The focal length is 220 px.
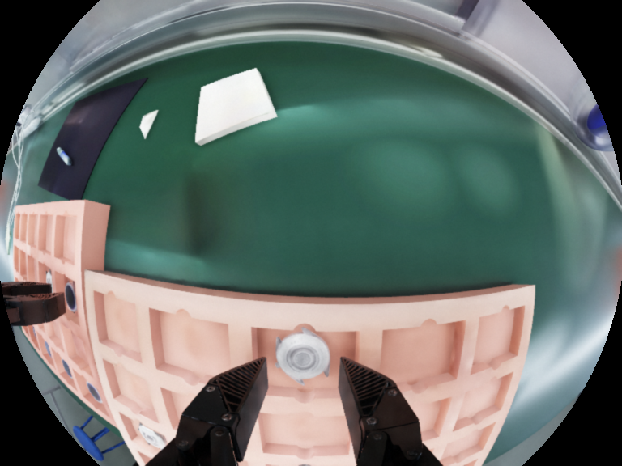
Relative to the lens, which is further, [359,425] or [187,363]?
[187,363]

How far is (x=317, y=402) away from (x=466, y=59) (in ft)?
1.486

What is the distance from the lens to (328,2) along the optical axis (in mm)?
156

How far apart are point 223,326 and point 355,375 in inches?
4.44

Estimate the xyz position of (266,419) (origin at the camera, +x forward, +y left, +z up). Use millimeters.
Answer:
(146, 42, -174)

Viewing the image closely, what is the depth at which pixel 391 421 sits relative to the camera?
0.061 meters

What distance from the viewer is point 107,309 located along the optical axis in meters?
0.158

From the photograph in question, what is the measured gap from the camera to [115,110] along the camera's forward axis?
21.2 cm

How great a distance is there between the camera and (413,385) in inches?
5.89

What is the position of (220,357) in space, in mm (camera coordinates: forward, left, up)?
(155, 78, -108)

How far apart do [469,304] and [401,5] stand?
339mm

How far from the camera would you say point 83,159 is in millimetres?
203

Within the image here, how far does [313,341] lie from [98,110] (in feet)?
1.674

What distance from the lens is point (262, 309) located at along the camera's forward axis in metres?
0.146

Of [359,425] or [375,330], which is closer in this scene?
[359,425]

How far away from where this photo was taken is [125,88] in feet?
0.712

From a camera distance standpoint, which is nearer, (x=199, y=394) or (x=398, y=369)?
(x=199, y=394)

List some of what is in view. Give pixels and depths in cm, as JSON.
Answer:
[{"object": "black mat", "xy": [87, 133], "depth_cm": 20.9}, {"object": "white rectangular block", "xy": [244, 94], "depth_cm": 19.8}]
